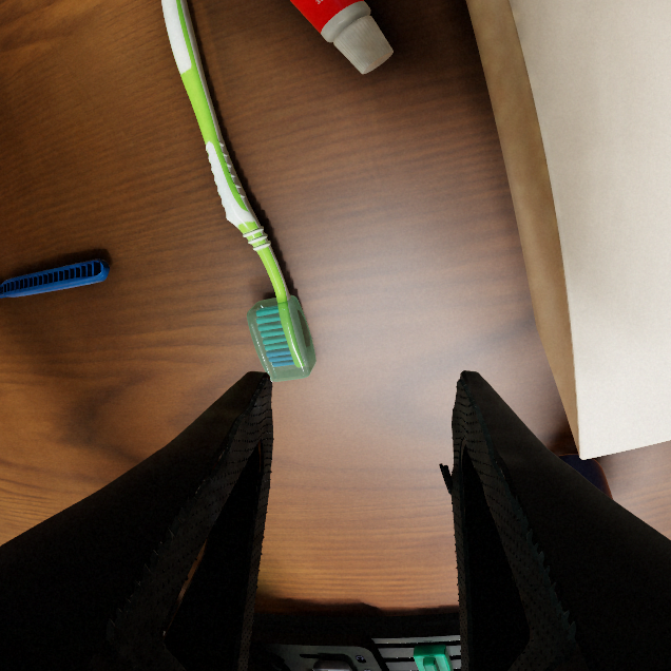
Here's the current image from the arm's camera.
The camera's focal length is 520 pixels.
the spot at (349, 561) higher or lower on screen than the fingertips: Lower
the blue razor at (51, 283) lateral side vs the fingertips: Left
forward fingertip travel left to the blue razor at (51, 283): 5.0 inches
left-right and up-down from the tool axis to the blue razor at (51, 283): Left by 6.6 inches and down by 2.2 inches
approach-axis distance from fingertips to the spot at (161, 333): 4.9 inches
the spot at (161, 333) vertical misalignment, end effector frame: Down by 3.2 inches
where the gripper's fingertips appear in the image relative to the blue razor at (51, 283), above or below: Below
